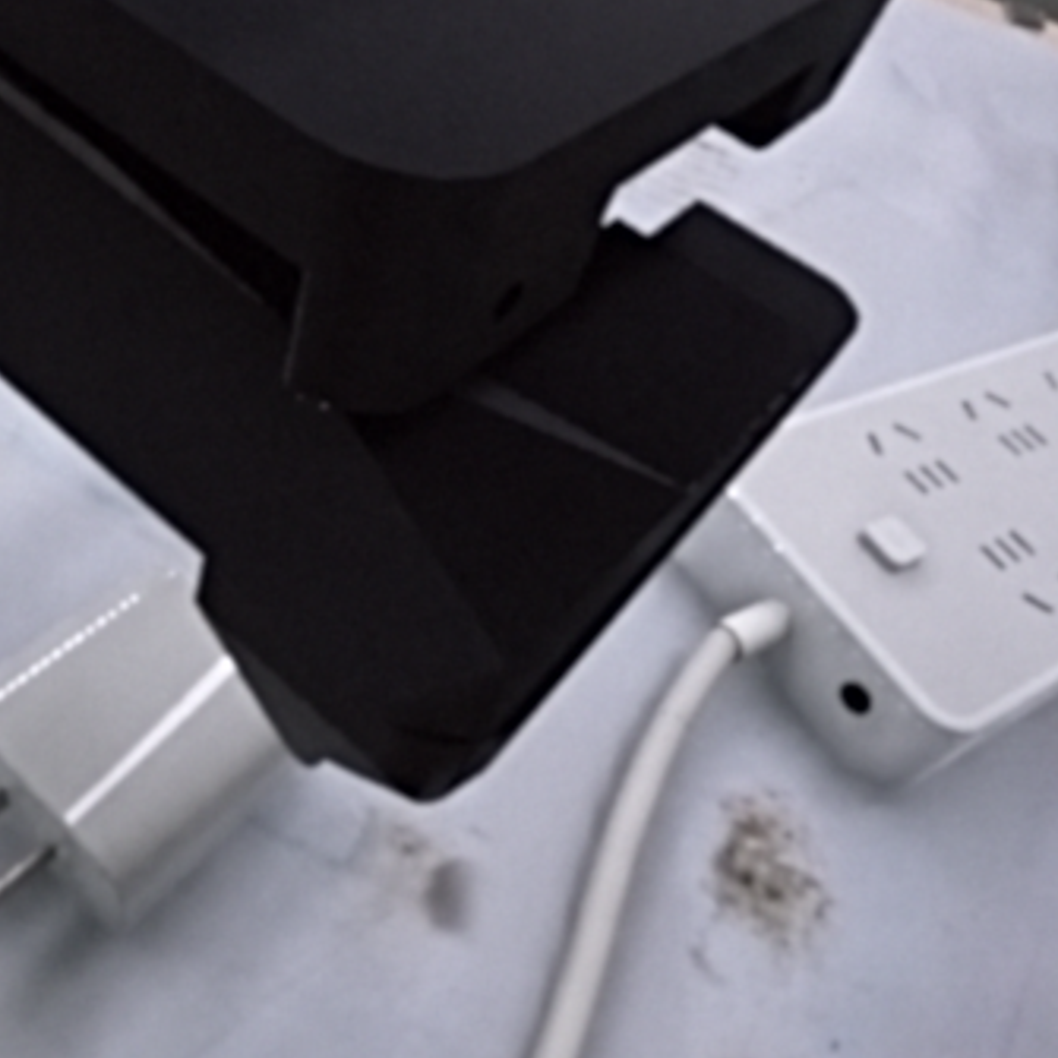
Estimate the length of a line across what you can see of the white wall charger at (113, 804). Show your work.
Real size ≈ 4.8 cm
Opposite edges: (13, 657), (170, 887)
Size in pixels = sqrt((170 - 13)^2 + (887 - 657)^2) = 278 px
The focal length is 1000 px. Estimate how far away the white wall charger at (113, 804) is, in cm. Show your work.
Depth = focal length * real size / size in pixels = 1000 * 4.8 / 278 = 17.3 cm
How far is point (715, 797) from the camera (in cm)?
21.8
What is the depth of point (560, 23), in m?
0.049
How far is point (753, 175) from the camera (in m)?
0.412
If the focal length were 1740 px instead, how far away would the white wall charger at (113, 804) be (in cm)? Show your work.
Depth = focal length * real size / size in pixels = 1740 * 4.8 / 278 = 30.0 cm
